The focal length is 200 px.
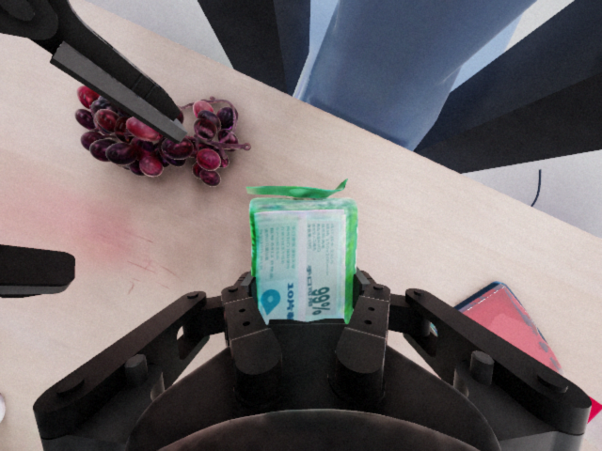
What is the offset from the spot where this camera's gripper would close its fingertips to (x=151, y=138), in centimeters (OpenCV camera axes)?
(-11.5, -10.5, 0.0)

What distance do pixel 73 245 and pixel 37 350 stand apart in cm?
13.3

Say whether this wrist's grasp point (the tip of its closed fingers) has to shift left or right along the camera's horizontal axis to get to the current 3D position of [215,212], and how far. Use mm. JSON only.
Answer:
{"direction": "left", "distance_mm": 87}

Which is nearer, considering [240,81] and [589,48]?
[240,81]

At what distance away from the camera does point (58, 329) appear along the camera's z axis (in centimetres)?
21.4

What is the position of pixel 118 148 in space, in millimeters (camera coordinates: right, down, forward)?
(-138, -58, 148)

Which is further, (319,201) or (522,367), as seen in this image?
(319,201)

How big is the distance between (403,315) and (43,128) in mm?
338

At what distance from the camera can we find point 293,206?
0.380 ft

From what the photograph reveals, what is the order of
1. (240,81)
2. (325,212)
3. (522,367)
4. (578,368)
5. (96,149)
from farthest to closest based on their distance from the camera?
(578,368) > (240,81) > (96,149) > (325,212) > (522,367)

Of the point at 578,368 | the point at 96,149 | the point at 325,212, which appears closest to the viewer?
the point at 325,212

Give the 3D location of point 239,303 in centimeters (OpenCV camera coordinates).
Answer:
(-2.6, 3.3, 8.1)

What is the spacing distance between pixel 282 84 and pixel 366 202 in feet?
1.355

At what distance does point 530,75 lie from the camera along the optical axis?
0.268 m

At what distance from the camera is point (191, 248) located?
0.200 metres

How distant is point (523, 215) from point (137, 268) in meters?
0.389

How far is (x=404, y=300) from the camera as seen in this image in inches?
3.97

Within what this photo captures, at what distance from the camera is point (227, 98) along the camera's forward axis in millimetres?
181

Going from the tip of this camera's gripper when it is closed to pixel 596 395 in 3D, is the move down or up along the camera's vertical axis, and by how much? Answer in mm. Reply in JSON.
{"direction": "down", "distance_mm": 145}

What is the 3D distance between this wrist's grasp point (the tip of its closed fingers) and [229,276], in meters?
0.095

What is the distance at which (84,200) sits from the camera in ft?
0.641

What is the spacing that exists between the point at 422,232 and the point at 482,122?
11.10 inches

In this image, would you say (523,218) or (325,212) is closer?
(325,212)

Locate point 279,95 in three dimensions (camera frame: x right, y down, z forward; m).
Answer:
(-0.019, -0.120, 0.180)

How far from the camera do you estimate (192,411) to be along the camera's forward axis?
4.6cm

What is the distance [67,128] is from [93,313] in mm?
189

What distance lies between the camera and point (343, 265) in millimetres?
121
